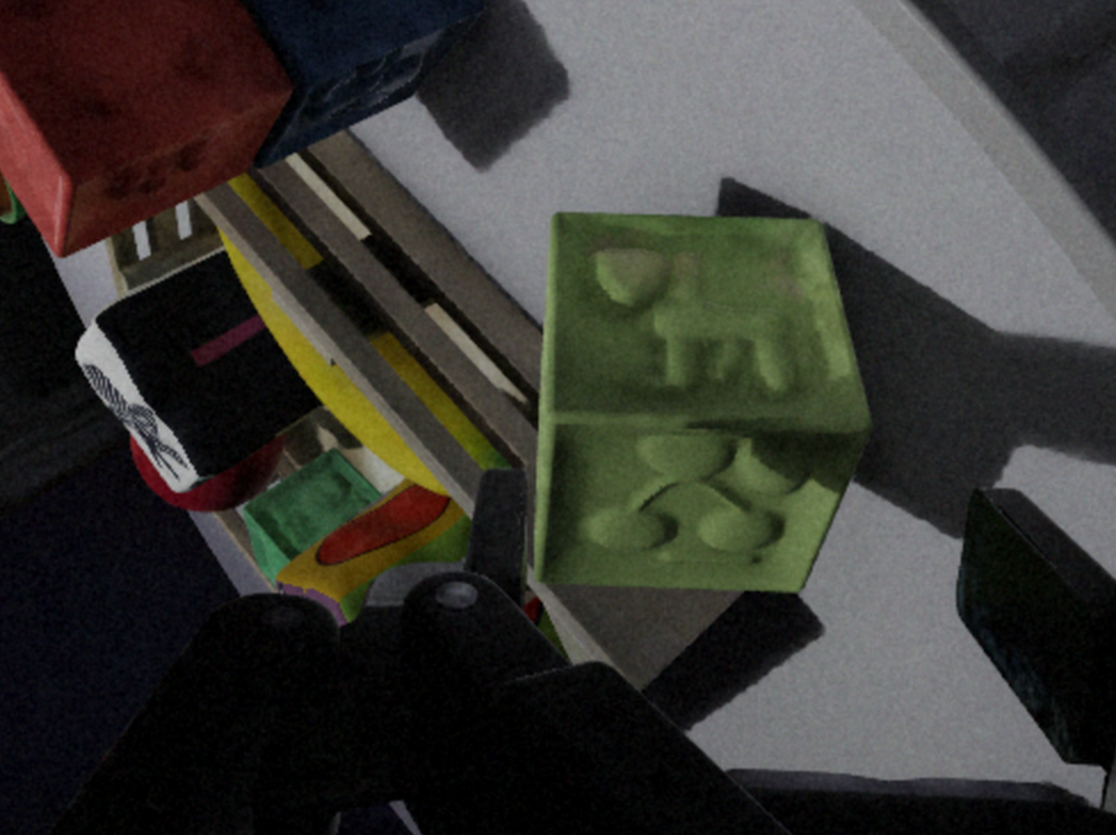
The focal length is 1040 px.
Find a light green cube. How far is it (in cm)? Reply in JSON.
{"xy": [676, 466], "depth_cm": 18.0}
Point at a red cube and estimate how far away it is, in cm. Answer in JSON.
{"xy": [181, 85], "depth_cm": 22.0}
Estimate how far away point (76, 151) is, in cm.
20.6
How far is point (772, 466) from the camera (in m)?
0.179
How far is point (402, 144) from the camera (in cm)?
31.8
